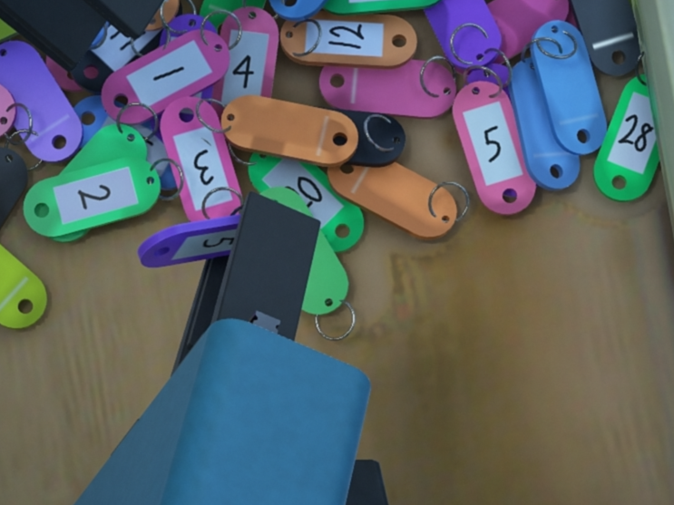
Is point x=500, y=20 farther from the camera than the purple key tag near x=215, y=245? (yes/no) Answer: Yes.
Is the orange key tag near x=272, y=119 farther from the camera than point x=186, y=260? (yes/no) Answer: Yes.
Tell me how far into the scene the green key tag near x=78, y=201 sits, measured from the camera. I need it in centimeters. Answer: Estimated at 83.3 centimeters.
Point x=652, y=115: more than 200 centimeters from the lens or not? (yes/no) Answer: No.
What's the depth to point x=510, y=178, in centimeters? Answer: Maybe 83.8 centimeters.
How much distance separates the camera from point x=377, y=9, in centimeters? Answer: It's 85.1 centimeters away.
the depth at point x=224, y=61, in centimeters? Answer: I'd say 84.3 centimeters.
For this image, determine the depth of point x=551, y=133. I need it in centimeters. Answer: Depth: 84.2 centimeters.
